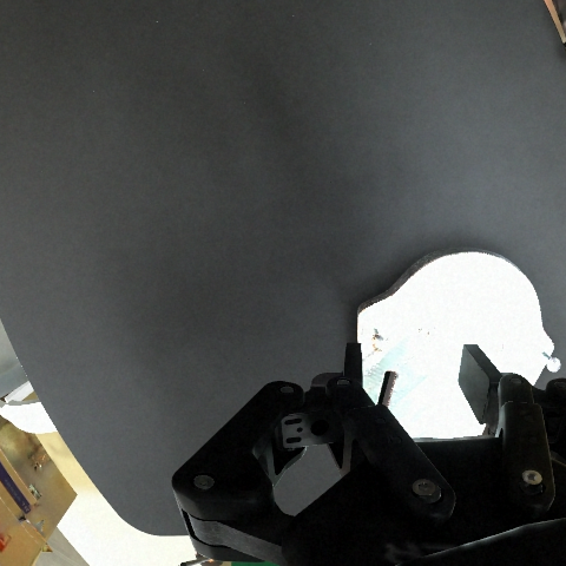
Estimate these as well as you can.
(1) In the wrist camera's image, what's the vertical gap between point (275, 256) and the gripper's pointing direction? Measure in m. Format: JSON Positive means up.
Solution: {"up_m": 0.026}
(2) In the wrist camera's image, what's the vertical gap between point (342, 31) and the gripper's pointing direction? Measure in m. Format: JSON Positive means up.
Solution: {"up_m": 0.216}
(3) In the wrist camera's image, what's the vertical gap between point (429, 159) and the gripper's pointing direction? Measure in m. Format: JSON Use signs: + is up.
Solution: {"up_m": 0.106}
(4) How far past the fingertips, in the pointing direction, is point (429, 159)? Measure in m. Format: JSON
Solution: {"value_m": 0.139}
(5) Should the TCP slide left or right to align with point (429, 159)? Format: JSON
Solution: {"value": "right"}
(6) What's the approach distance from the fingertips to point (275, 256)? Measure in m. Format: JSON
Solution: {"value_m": 0.135}
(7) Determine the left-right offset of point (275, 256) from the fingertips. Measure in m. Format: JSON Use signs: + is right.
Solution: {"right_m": -0.091}
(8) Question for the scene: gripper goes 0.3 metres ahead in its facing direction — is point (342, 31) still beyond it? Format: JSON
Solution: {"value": false}
